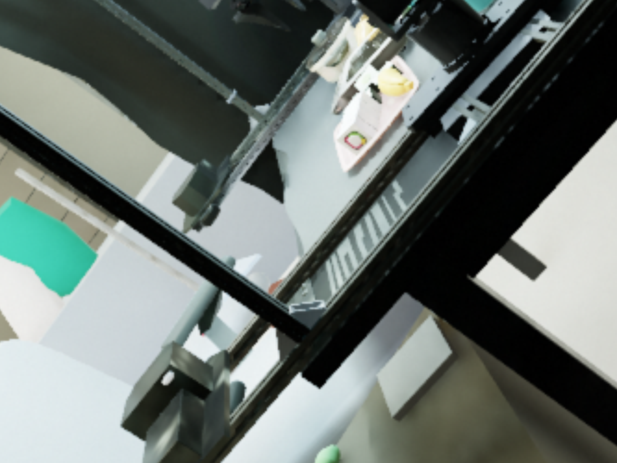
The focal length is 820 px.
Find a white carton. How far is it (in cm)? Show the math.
Pixel: (436, 354)
Opposite edges: (385, 400), (446, 334)
Apparent size = √((446 - 385)² + (400 - 334)²) = 90 px
True size ≈ 11.4 cm
Depth = focal length × true size / apparent size = 820 × 11.4 / 90 = 103.9 cm
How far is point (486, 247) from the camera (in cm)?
81.8
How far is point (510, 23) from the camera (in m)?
0.804
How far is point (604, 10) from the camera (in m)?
0.709
